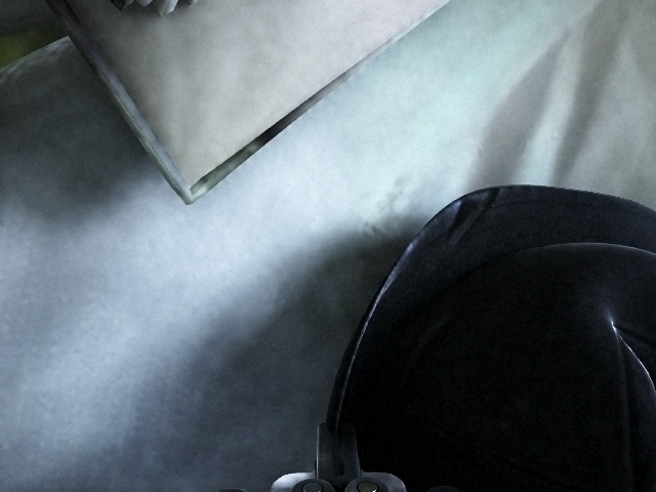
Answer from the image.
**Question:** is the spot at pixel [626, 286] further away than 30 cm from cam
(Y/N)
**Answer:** N

